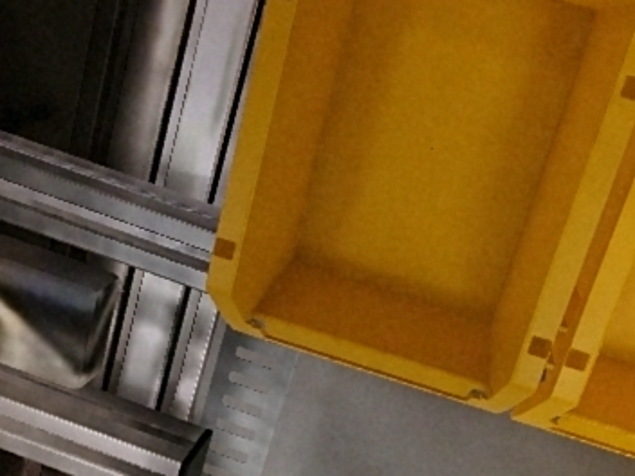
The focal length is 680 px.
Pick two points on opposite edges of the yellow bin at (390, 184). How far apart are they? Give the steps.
Real size ≈ 12.0 cm
Edges: (245, 98), (607, 198)
Apparent size = √((607 − 245)² + (198 − 98)²) = 376 px
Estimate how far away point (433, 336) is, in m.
0.29
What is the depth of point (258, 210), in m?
0.24
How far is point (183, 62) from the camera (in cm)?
31.1
